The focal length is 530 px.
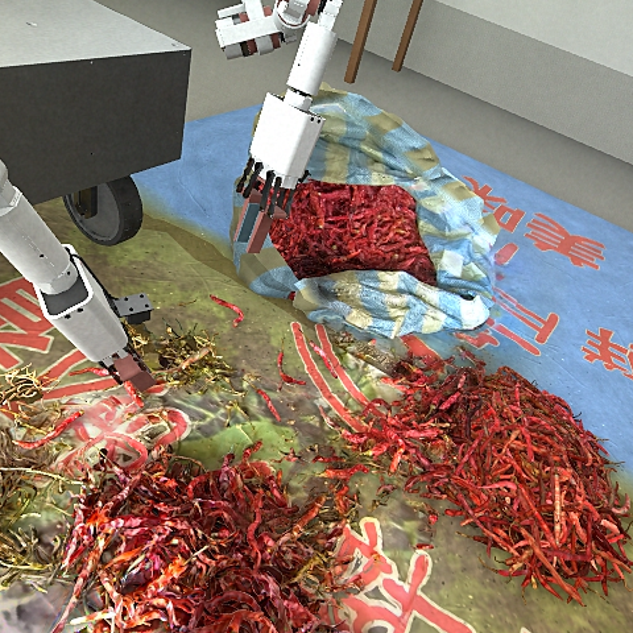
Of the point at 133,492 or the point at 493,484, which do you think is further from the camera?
the point at 493,484

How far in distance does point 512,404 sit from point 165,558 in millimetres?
607

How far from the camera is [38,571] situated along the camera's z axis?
61.3 cm

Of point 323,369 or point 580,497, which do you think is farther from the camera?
point 323,369

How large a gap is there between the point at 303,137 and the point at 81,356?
48.7 centimetres

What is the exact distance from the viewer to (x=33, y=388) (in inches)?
30.58

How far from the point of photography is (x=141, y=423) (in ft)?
2.55

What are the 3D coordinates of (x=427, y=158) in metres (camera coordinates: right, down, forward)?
(0.248, -0.350, 1.139)

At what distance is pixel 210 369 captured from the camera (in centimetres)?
87.5

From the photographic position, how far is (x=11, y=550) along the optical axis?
61.9cm

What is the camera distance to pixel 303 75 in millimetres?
624

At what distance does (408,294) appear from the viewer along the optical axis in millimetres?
1023

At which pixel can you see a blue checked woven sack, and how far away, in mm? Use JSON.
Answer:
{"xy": [373, 309], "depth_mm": 1020}

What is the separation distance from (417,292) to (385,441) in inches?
13.11

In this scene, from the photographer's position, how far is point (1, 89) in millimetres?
619

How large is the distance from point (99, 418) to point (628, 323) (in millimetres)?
1223

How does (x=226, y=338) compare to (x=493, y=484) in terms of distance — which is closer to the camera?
(x=493, y=484)

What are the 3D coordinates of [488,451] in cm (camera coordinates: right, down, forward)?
(27.0, 21.0, 83.1)
